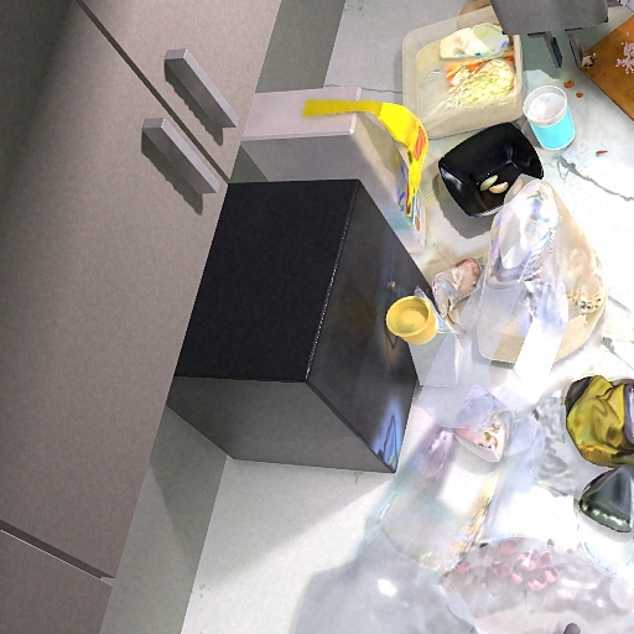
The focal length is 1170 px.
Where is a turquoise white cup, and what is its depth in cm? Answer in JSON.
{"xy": [552, 104], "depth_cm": 183.6}
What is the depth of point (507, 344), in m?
1.67
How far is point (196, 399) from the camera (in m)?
1.59
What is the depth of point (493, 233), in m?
1.65
